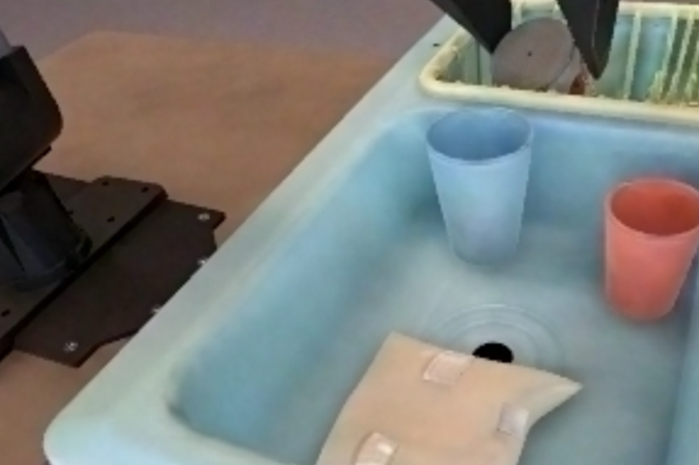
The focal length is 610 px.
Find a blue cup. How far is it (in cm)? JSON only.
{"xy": [476, 178], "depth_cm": 26.9}
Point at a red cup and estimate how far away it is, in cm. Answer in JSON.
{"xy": [639, 237], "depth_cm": 24.1}
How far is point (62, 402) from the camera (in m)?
0.360
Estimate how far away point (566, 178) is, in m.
0.314
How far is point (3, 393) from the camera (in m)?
0.369
